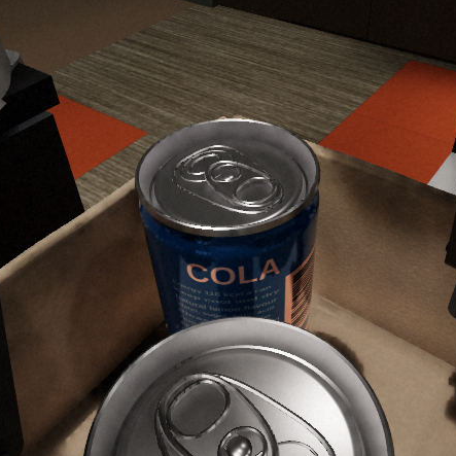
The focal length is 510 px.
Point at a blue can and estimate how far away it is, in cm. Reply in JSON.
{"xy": [231, 229], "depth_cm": 12.4}
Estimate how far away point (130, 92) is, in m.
1.915
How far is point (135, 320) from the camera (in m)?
0.246
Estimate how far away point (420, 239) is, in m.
0.212
